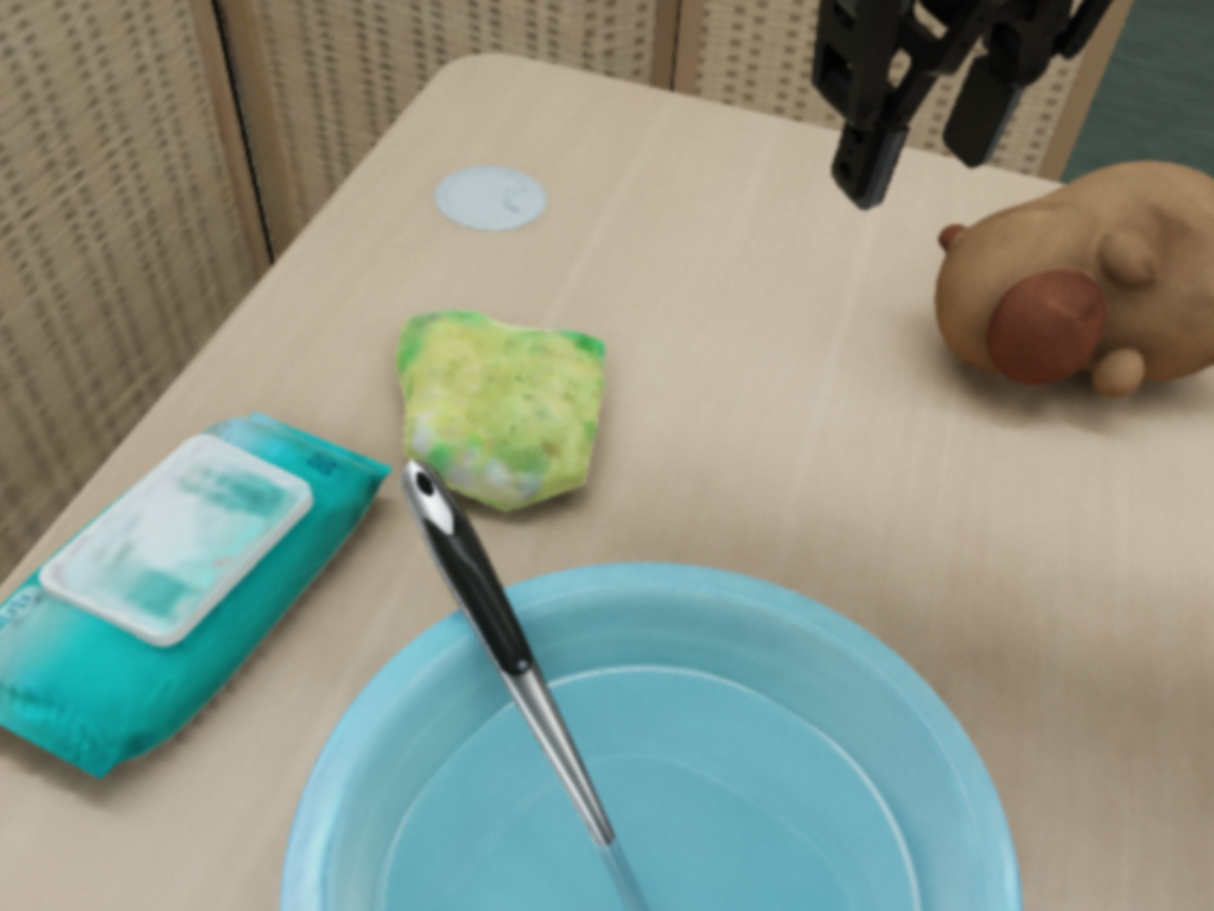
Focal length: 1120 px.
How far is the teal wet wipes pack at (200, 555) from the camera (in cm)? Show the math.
True span ≈ 18.6 cm
Edges: (21, 735), (318, 438)
Span in pixels = √((318 − 21)² + (735 − 438)²) = 420 px
Depth = focal length × true span ÷ span in pixels = 1120 × 18.6 ÷ 420 = 49.6 cm
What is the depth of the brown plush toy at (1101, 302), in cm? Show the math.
True span ≈ 13.6 cm
Edges: (1100, 393), (1104, 167)
Span in pixels = √((1104 − 1100)² + (393 − 167)²) = 226 px
Depth = focal length × true span ÷ span in pixels = 1120 × 13.6 ÷ 226 = 67.4 cm
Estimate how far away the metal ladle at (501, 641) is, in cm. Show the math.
True span ≈ 17.0 cm
Edges: (411, 460), (603, 844)
Span in pixels = √((603 − 411)² + (844 − 460)²) = 429 px
Depth = focal length × true span ÷ span in pixels = 1120 × 17.0 ÷ 429 = 44.4 cm
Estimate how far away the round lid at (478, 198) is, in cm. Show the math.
True span ≈ 7.8 cm
Edges: (433, 198), (547, 198)
Span in pixels = 547 − 433 = 114 px
Depth = focal length × true span ÷ span in pixels = 1120 × 7.8 ÷ 114 = 76.6 cm
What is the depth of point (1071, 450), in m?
0.687
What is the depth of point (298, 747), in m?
0.506
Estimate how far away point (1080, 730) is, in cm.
55.8
